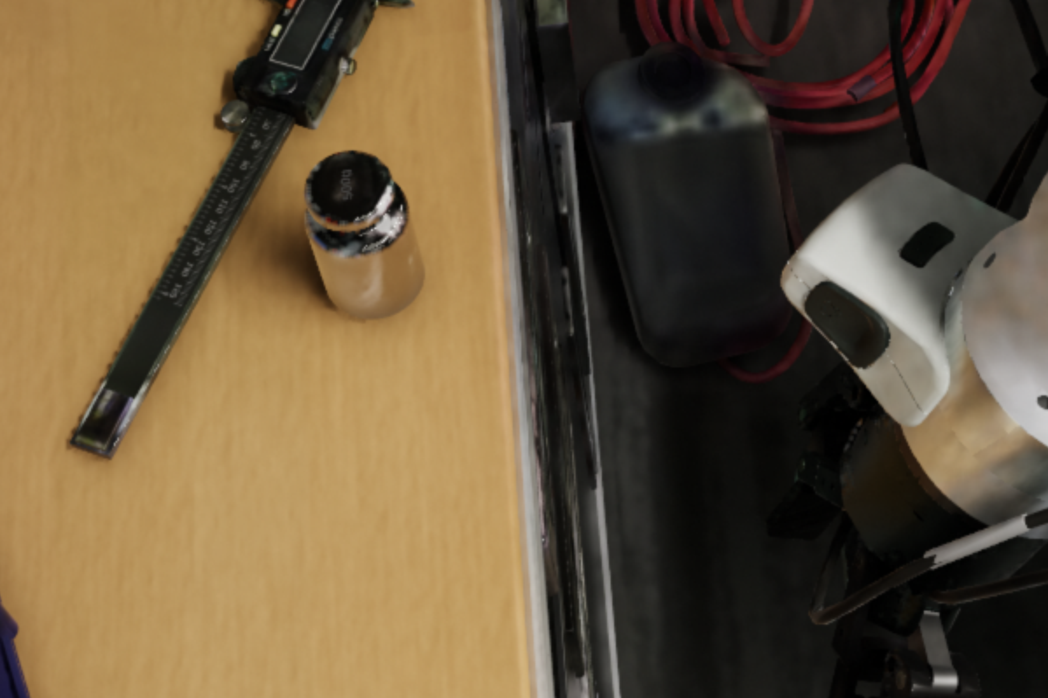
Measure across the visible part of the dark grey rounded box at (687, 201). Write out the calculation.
True size ≈ 14.8 cm
Edges: (607, 222), (778, 178)
Apparent size = √((778 - 607)² + (222 - 178)²) = 177 px
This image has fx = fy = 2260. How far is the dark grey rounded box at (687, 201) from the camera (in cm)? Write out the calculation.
Distance from the camera = focal length · true size / apparent size = 2260 · 14.8 / 177 = 189.0 cm
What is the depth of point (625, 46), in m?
2.051
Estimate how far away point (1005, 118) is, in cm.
198.8
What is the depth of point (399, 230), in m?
0.803
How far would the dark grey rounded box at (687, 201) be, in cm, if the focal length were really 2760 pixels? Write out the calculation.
Distance from the camera = focal length · true size / apparent size = 2760 · 14.8 / 177 = 230.8 cm
